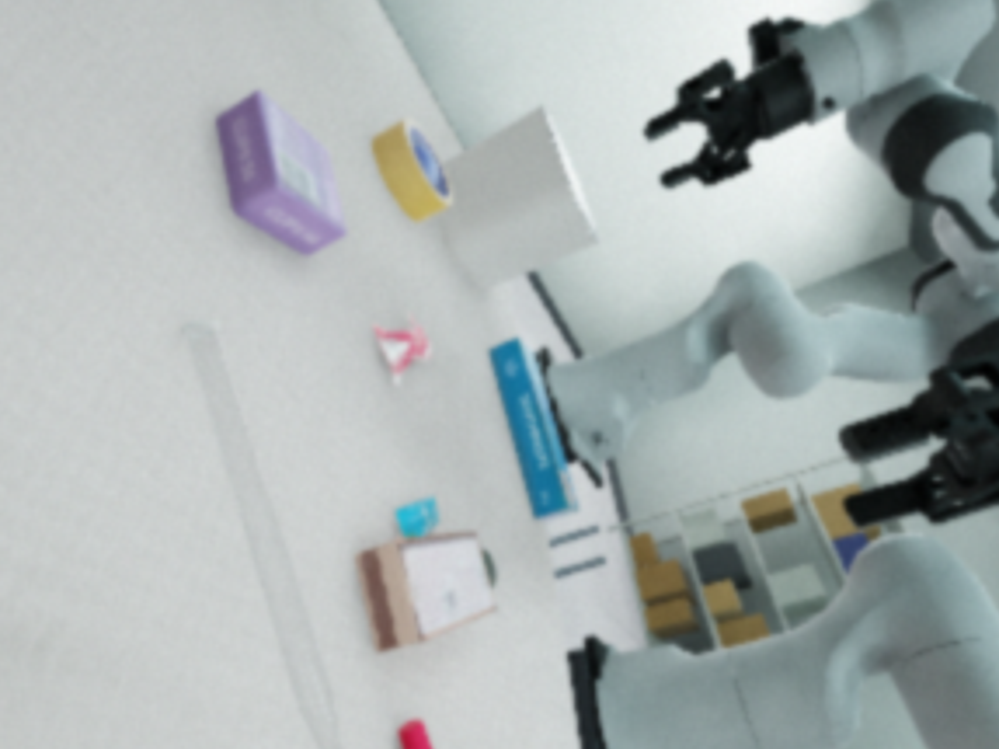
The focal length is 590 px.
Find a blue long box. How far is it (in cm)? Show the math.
Location: (523, 398)
Edge pixels: (507, 342), (558, 518)
Size in pixels = √((558 - 507)² + (518 - 342)²) = 183 px
True size ≈ 21.7 cm
Distance = focal length × true size / size in pixels = 590 × 21.7 / 183 = 70.0 cm
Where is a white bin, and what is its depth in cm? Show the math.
Location: (520, 193)
Edge pixels: (442, 237), (574, 171)
Size in pixels = √((574 - 442)² + (237 - 171)²) = 148 px
True size ≈ 16.8 cm
Distance = focal length × true size / size in pixels = 590 × 16.8 / 148 = 67.0 cm
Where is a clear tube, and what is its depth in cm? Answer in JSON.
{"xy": [255, 520], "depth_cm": 26.5}
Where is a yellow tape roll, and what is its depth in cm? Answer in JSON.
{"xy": [405, 137], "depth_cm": 58.3}
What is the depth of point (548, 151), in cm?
66.0
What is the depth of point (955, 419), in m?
0.296
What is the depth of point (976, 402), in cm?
27.9
